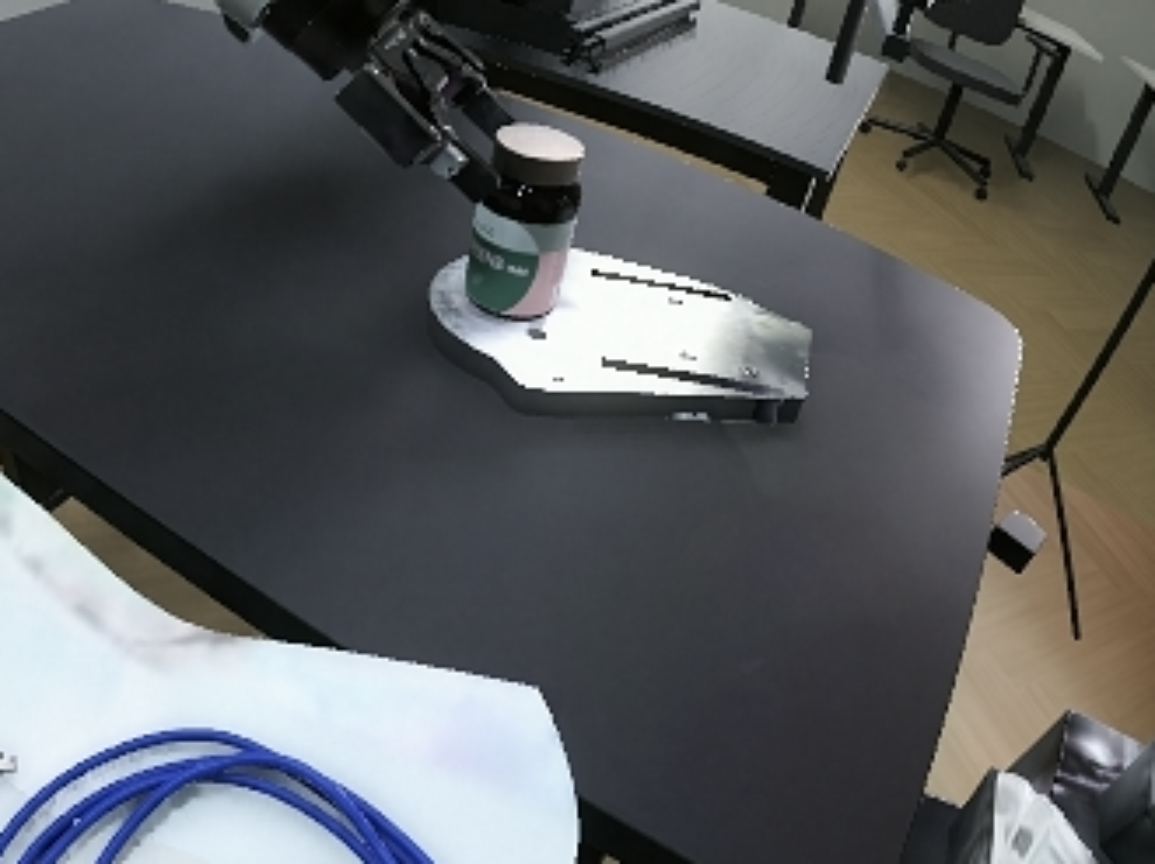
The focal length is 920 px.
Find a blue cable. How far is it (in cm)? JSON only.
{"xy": [397, 851], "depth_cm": 37.5}
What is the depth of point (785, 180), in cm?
100.3
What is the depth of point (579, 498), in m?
0.513
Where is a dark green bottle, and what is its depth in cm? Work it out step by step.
Position in the image: (519, 285)
Edges: (471, 237), (566, 257)
Size in pixels = √((566 − 471)² + (257 − 237)²) = 97 px
Real size ≈ 6.1 cm
Depth = focal length × real size ÷ size in pixels = 920 × 6.1 ÷ 97 = 57.9 cm
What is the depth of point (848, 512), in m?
0.539
